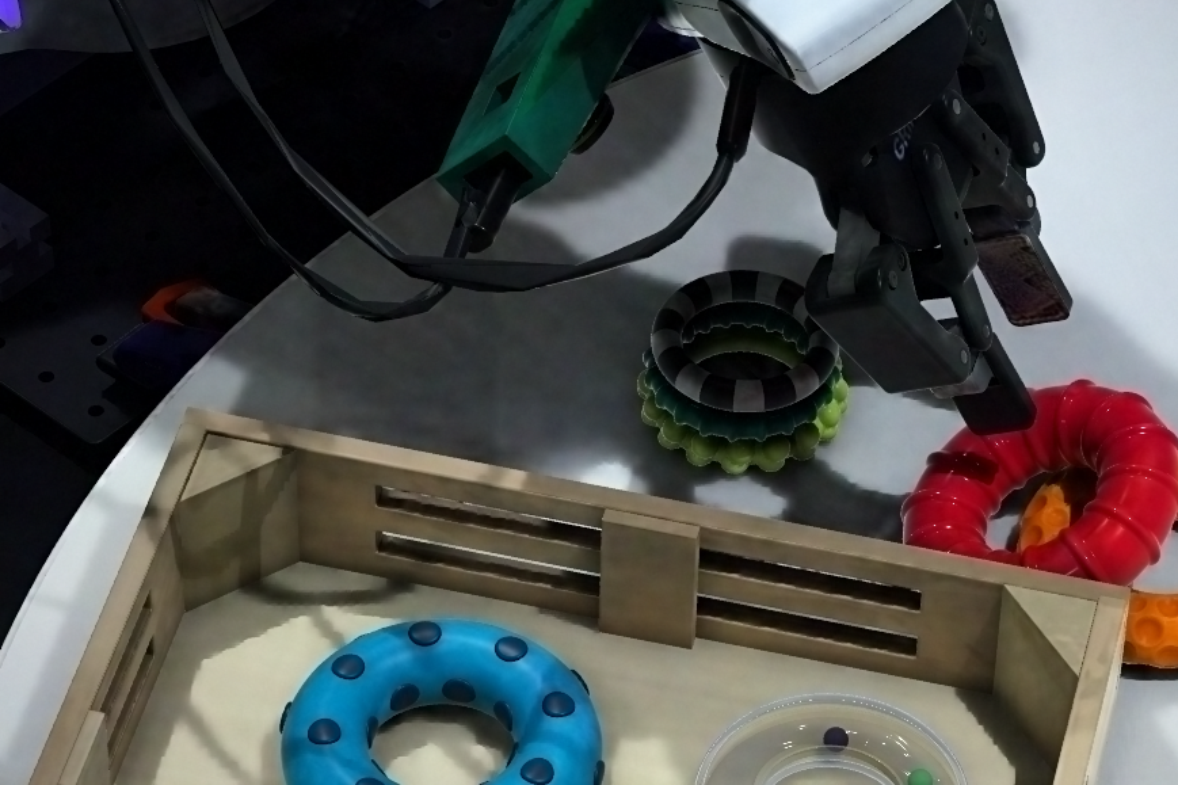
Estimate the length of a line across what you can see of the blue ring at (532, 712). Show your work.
Actual size ≈ 9.2 cm
Edges: (290, 701), (592, 701)
Size in pixels = 592 - 290 = 302 px
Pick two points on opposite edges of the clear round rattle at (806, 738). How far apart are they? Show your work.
Actual size ≈ 6.8 cm
Edges: (717, 738), (940, 738)
Size in pixels = 940 - 717 = 223 px
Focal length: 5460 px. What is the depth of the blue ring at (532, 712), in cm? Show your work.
Depth = focal length · actual size / size in pixels = 5460 · 9.2 / 302 = 166.3 cm
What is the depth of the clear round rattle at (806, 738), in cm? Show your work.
Depth = focal length · actual size / size in pixels = 5460 · 6.8 / 223 = 166.5 cm
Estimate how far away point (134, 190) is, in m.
2.001
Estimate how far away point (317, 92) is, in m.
2.041
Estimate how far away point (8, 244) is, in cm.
194.4
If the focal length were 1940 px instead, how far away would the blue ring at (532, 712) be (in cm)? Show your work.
Depth = focal length · actual size / size in pixels = 1940 · 9.2 / 302 = 59.1 cm
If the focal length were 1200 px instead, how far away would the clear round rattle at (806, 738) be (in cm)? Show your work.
Depth = focal length · actual size / size in pixels = 1200 · 6.8 / 223 = 36.6 cm
